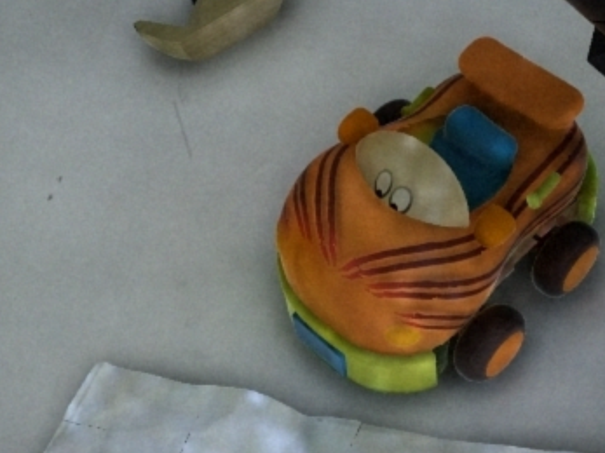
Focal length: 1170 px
The orange toy car at (x=422, y=250) sits 14.7 inches from the camera.
The distance from the spot at pixel (x=316, y=58) to the orange toy car at (x=422, y=250) is 6.0 inches.
The range from the camera to the spot at pixel (x=342, y=326) is 15.4 inches.
The distance between the camera and the spot at pixel (x=89, y=4) comes out to 21.0 inches.
Between the spot at pixel (x=316, y=58) and the spot at pixel (x=380, y=321), the one more in the foreground is the spot at pixel (x=380, y=321).
